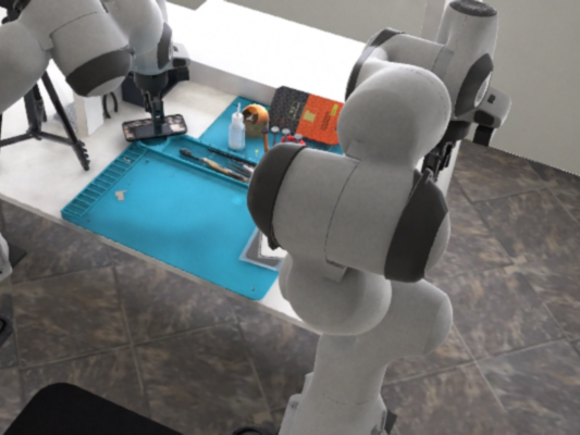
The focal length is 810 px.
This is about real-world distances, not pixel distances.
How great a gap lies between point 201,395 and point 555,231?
1.44 meters

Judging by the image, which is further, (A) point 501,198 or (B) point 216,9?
(A) point 501,198

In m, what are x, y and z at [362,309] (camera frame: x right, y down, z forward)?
(0.080, 0.101, 0.897)

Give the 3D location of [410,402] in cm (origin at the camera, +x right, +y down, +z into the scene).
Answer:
(35.3, 54.3, 238.4)

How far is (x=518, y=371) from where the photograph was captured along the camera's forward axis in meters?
2.49

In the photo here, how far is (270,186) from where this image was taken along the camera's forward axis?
83.7 cm

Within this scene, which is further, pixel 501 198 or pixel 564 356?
pixel 501 198

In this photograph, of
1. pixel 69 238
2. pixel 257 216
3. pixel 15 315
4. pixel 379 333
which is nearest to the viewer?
pixel 257 216

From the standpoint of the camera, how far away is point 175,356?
244.5 cm

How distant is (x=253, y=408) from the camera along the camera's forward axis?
233.3cm

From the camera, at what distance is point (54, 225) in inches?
110.46

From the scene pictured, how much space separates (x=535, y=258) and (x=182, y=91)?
145.3cm

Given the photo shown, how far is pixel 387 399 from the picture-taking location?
238.6 centimetres

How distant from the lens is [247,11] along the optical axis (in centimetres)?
225.6

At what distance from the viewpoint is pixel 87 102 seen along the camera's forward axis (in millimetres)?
1856

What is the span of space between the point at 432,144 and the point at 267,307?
748 mm

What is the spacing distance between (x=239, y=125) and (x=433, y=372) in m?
1.07
